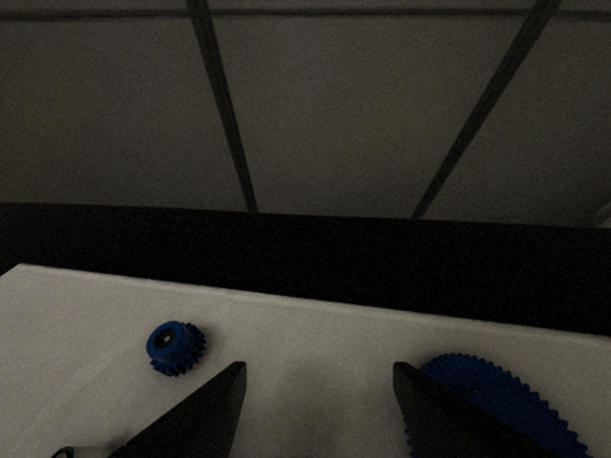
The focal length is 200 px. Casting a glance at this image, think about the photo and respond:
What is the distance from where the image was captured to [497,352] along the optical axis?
0.102 metres

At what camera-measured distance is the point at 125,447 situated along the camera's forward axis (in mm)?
36

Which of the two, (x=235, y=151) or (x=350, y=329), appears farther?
(x=235, y=151)

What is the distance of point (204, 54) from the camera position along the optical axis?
648 mm

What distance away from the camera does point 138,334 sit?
0.357 feet

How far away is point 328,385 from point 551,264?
19.4cm

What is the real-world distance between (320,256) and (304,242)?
0.78 inches

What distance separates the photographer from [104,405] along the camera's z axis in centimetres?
8.7

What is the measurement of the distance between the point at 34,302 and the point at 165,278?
0.071 metres

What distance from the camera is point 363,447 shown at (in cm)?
7.8

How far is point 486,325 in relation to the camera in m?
0.112

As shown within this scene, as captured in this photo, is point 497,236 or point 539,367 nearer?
point 539,367

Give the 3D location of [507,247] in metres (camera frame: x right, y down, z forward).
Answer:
(0.170, 0.016, 0.164)

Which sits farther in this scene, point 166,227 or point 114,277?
point 166,227

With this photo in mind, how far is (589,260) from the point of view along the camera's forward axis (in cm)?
15.5

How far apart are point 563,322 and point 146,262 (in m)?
0.287

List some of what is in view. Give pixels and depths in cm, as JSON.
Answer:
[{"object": "small blue gear", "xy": [184, 348], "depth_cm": 9.1}]

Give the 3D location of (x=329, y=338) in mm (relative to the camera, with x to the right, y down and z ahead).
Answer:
(13, 60, 107)
